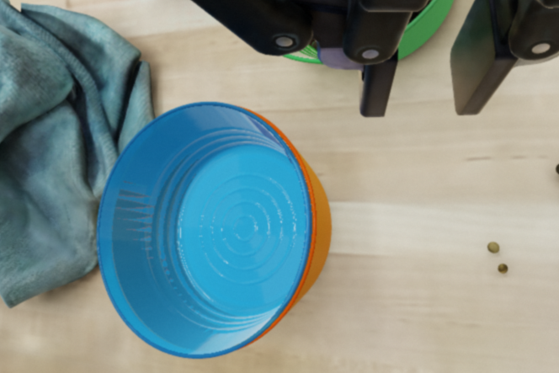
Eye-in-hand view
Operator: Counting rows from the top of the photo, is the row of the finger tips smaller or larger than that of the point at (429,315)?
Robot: Smaller.
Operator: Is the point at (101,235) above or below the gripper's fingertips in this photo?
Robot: Below.
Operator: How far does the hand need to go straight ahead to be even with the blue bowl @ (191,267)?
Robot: ~6.3 inches.
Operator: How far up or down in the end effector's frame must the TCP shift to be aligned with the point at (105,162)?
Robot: 1.2 inches up.
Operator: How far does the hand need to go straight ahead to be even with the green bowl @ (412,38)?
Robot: ~2.8 inches.
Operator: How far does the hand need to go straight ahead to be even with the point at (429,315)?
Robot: ~4.9 inches.
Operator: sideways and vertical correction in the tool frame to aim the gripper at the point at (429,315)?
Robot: 0.9 inches right, 2.3 inches down.
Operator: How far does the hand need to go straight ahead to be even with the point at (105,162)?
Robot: ~6.3 inches.
